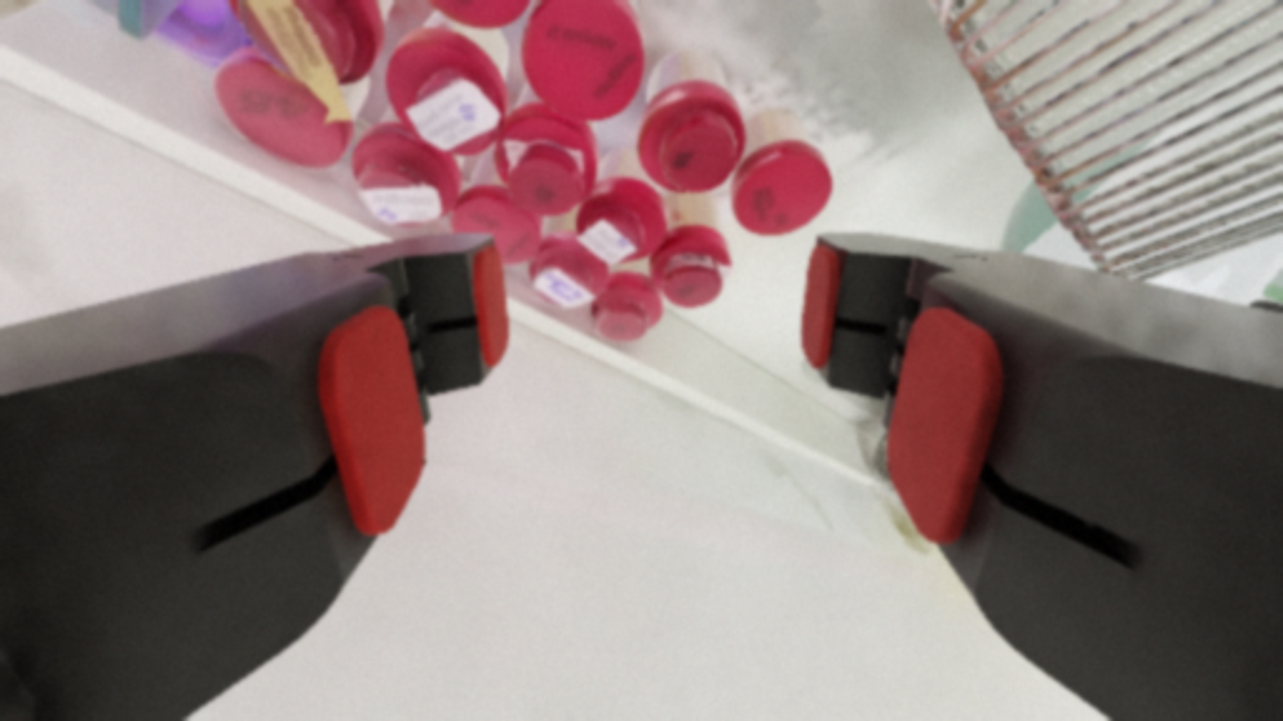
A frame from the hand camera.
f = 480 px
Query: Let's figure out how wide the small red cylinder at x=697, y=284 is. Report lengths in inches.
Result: Around 1.5 inches across.
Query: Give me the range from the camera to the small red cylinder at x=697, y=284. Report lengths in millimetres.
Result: It's roughly 302 millimetres from the lens.
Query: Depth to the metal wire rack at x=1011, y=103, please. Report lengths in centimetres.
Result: Its depth is about 13.5 centimetres.
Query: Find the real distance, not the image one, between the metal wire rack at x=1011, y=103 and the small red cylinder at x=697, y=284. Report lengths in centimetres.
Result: About 18.2 centimetres apart.
